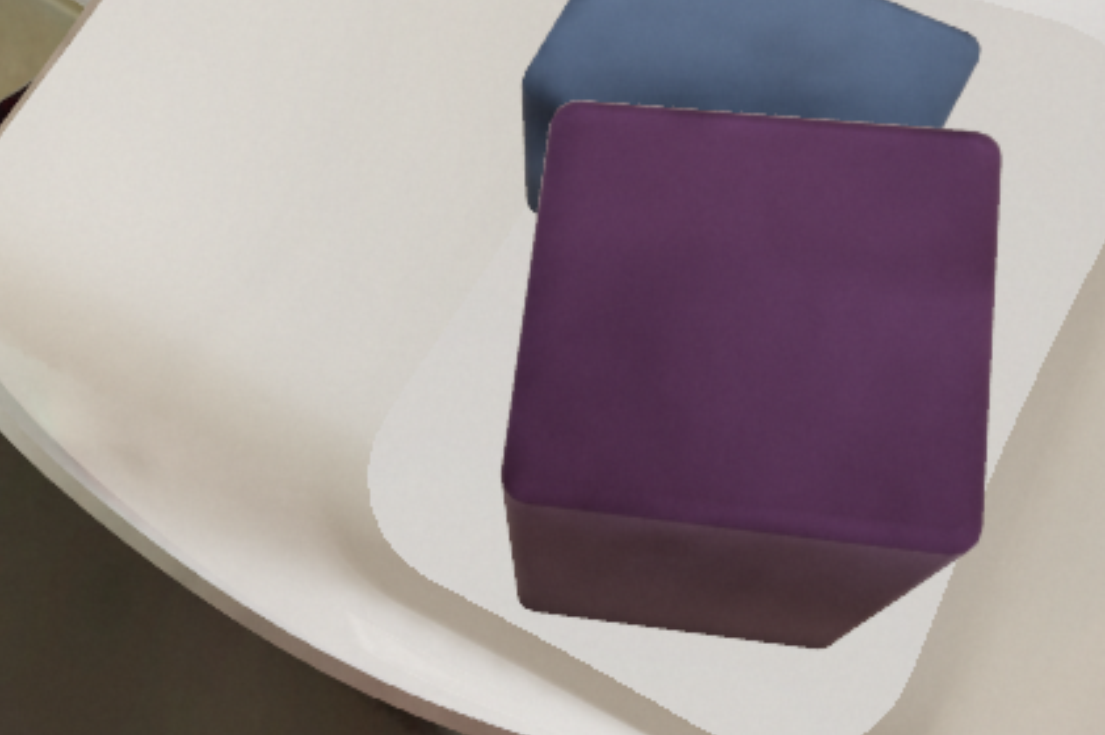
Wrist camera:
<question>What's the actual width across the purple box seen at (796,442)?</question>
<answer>6.1 centimeters</answer>
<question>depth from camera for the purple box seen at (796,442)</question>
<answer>16.7 centimeters</answer>
